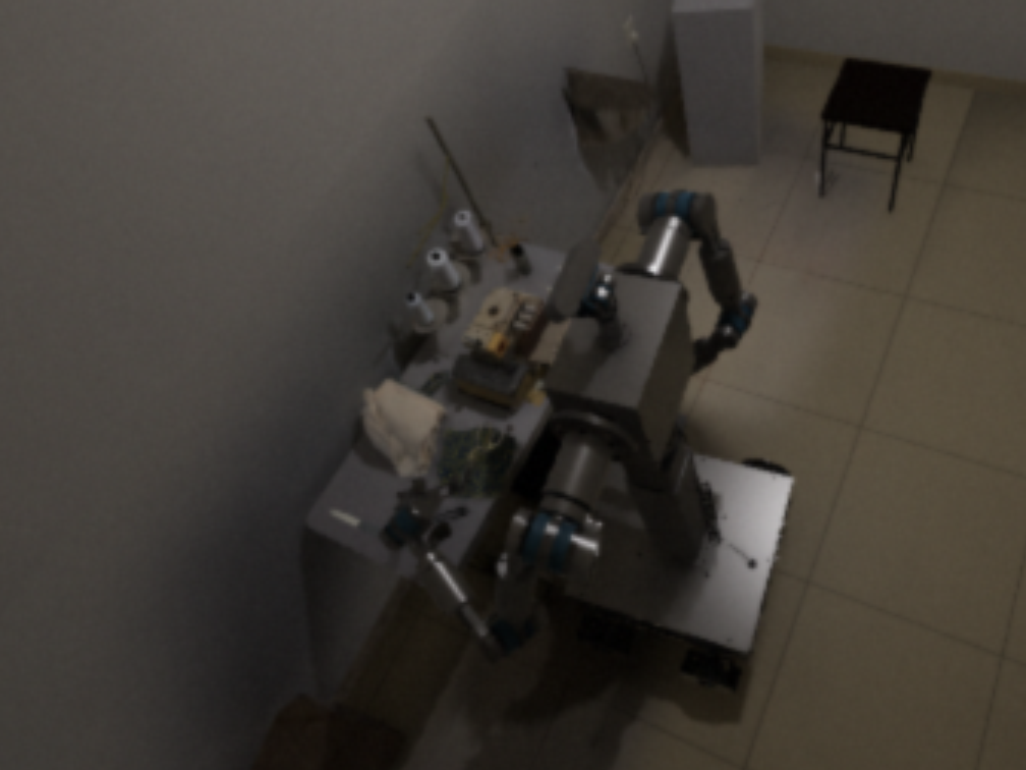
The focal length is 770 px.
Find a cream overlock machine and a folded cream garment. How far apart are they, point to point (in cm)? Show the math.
Cream overlock machine: at (490, 343), depth ≈ 210.2 cm
Folded cream garment: at (416, 423), depth ≈ 216.7 cm
Difference in the image plane ≈ 31.0 cm
Depth difference = 216.7 − 210.2 = 6.5 cm
Total distance = √(difference in the image plane² + depth difference²) = √(31.0² + 6.5²) = 31.7 cm
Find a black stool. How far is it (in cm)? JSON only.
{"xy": [884, 96], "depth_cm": 296.7}
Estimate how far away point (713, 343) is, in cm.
186.5
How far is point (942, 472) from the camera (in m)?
2.687
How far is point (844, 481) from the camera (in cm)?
273.0
